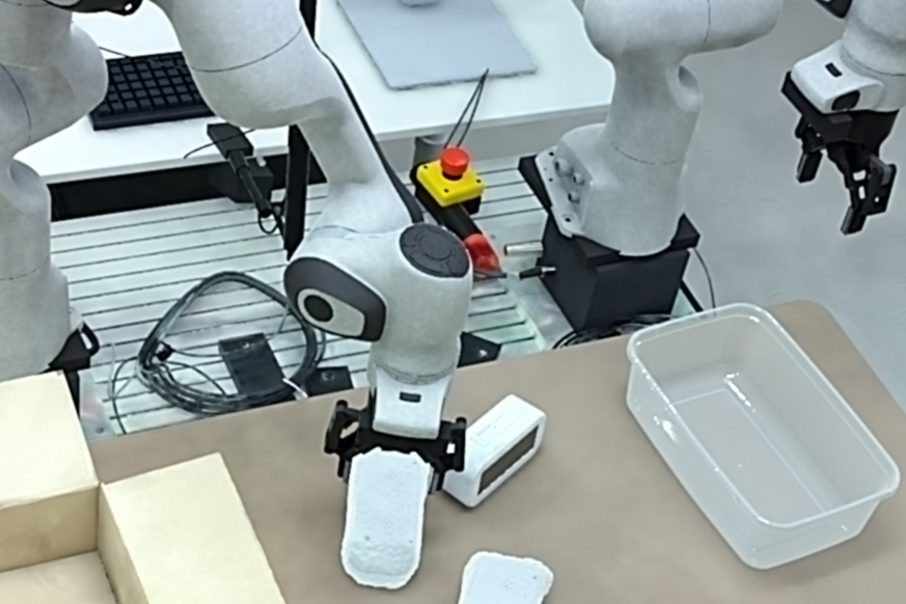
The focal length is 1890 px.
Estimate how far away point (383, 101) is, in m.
2.699
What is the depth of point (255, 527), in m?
2.033
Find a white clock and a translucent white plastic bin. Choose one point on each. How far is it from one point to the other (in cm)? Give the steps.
White clock: at (511, 424), depth ≈ 211.3 cm
Translucent white plastic bin: at (778, 495), depth ≈ 221.3 cm
Difference across the image ≈ 32.2 cm
Depth difference = 221.3 − 211.3 = 10.0 cm
Total distance = √(difference across the image² + depth difference²) = √(32.2² + 10.0²) = 33.7 cm
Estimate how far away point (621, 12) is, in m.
2.157
